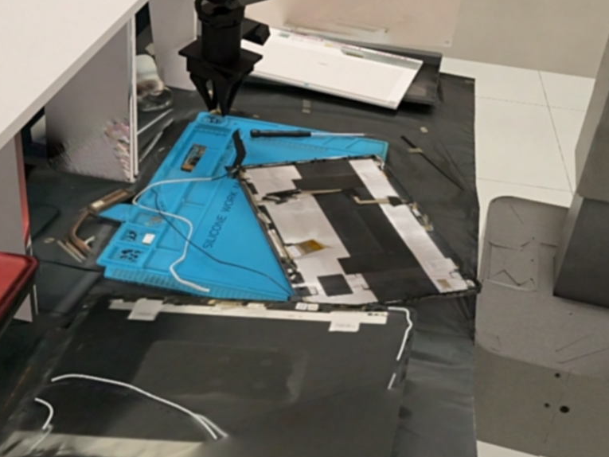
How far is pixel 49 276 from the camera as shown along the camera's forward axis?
96.8 centimetres

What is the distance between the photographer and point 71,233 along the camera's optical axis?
1.035 m

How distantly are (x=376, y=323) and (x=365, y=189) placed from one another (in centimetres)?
38.5

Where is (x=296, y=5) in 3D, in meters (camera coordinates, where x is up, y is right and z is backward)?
(0.425, -0.015, -1.625)

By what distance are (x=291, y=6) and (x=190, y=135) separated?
18.42 inches

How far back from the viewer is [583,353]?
52.80 inches

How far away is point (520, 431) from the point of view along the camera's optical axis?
1390 mm

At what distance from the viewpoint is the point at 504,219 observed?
165.4 centimetres

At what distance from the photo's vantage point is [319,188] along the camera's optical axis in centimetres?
118.6

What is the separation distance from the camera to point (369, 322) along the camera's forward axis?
2.761 ft

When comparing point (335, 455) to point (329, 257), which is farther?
point (329, 257)

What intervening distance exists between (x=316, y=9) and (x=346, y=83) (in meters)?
0.258

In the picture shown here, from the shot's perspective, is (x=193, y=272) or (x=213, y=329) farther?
(x=193, y=272)

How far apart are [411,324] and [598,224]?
66.8 centimetres

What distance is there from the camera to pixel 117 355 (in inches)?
32.47

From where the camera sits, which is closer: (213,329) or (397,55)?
(213,329)

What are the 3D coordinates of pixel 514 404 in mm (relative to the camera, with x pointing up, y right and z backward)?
(-277, 330, -1364)

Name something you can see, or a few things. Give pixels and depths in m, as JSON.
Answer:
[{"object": "copper heat sink", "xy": [119, 198], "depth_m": 1.106}, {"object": "black lid cover", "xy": [337, 380], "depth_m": 0.777}, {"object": "disassembled laptop lid", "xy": [342, 235], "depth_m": 1.094}]
